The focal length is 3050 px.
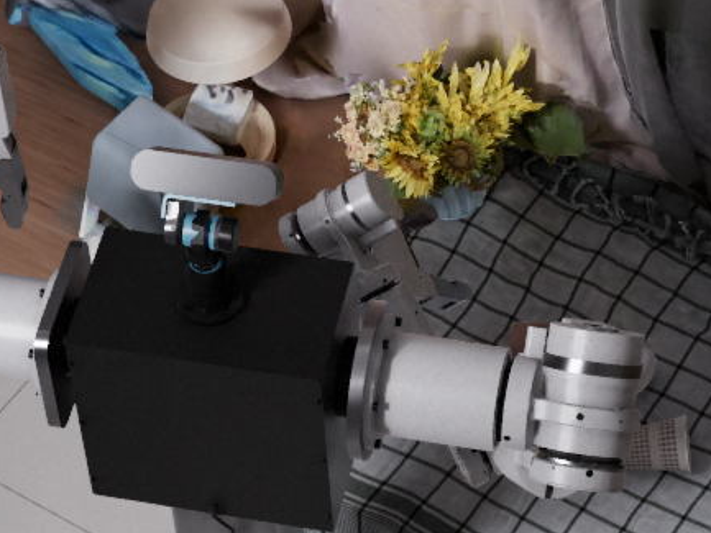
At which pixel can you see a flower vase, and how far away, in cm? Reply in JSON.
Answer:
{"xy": [417, 156], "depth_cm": 405.2}

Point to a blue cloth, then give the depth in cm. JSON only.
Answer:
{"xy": [73, 41], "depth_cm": 449.8}

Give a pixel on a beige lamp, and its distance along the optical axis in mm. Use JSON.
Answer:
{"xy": [225, 7], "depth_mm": 4170}

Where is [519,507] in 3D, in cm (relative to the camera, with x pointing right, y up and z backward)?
(21.4, -31.4, -396.9)

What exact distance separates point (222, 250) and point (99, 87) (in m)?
1.31

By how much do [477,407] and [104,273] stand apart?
43.2 centimetres

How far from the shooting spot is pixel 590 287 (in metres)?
4.20

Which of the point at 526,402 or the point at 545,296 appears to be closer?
the point at 526,402

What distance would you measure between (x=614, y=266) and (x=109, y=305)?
3.688ft

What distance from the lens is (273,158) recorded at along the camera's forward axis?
14.363 feet

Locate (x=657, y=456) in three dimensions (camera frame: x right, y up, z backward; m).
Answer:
(0.391, -0.247, -3.954)

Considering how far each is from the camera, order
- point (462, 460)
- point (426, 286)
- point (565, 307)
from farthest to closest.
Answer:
point (565, 307) > point (426, 286) > point (462, 460)

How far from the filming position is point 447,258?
424.4 centimetres

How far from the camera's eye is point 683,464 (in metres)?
3.95

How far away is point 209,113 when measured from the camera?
4356mm

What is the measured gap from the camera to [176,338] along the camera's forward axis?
128.13 inches

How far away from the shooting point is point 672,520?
155.37 inches

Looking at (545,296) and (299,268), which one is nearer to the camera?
(299,268)

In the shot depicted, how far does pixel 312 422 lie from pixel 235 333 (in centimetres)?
12.7

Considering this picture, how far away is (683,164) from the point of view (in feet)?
13.57
